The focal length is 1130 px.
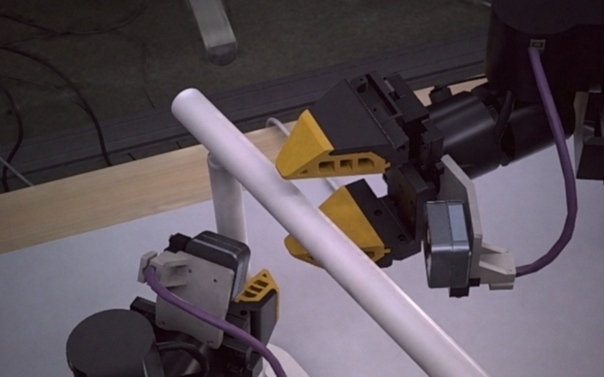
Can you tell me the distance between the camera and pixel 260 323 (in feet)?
2.785

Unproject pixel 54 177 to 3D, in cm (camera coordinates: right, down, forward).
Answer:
(-45.2, -2.1, 206.3)

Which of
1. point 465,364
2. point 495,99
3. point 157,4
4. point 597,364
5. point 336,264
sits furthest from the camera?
point 157,4

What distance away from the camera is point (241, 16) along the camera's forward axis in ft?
7.617

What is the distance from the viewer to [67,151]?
2.077m

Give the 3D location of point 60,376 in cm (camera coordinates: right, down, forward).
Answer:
(-22.9, 17.9, 107.2)

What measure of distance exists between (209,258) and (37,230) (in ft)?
1.538

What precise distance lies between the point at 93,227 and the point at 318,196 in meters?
0.243

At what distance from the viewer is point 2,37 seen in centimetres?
230.2

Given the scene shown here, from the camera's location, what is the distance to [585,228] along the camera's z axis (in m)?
1.164

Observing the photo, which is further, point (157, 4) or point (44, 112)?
point (157, 4)

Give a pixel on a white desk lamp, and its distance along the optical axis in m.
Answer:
(389, 301), 0.651 m

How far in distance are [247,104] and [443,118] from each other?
1.436m

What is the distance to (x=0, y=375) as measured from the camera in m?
1.075

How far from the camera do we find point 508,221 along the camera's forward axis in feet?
3.849

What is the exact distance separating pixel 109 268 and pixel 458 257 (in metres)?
0.573

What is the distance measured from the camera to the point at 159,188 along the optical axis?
123.9 centimetres

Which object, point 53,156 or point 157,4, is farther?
point 157,4
